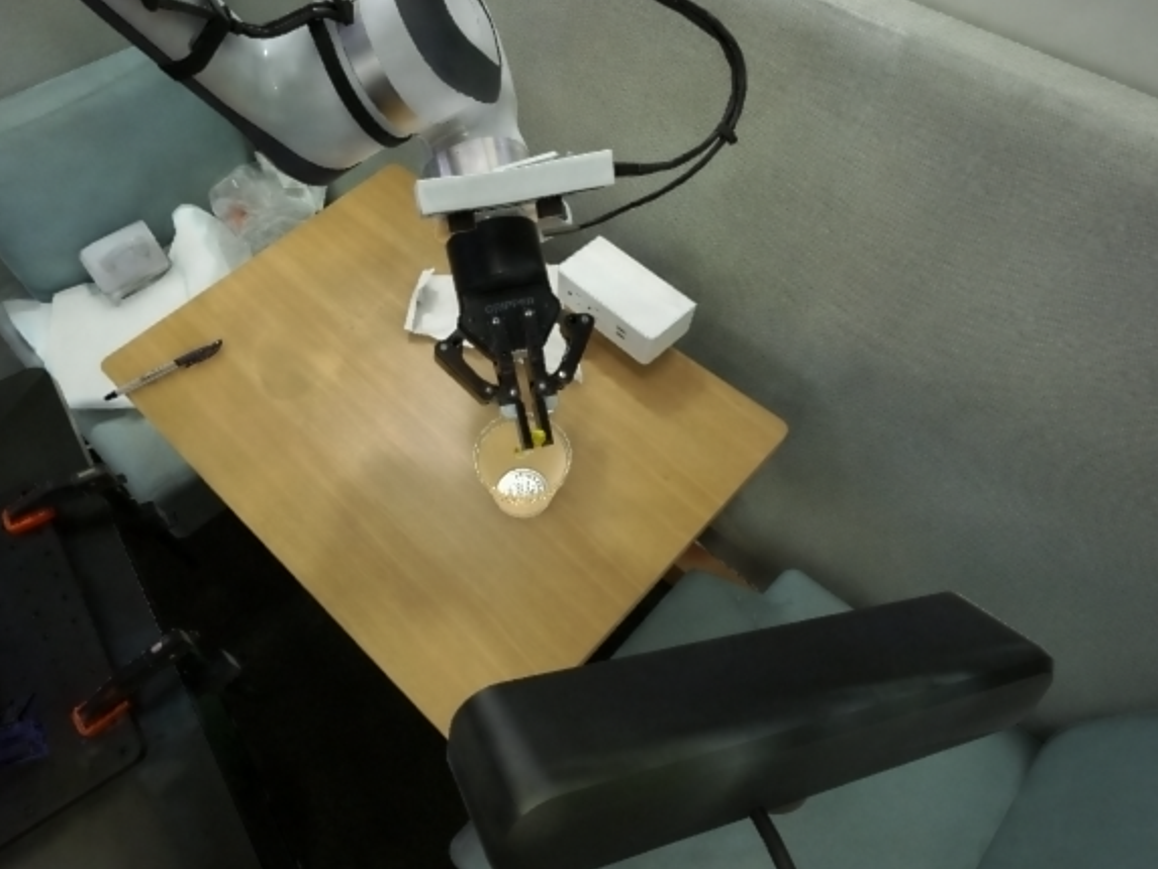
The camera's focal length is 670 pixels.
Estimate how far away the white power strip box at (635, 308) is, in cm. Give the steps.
Actual span ~ 14.8 cm
Opposite edges: (570, 257), (676, 340)
Span in pixels = sqrt((676 - 570)**2 + (340 - 257)**2) = 135 px
Depth = focal length * actual span / span in pixels = 670 * 14.8 / 135 = 73.5 cm
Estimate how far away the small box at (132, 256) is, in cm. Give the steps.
Actual span ~ 12.3 cm
Opposite edges: (95, 281), (155, 241)
Span in pixels = sqrt((155 - 95)**2 + (281 - 241)**2) = 72 px
Depth = focal length * actual span / span in pixels = 670 * 12.3 / 72 = 114.5 cm
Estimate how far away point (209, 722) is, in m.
1.222
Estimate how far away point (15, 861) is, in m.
0.510
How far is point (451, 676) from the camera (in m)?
0.613
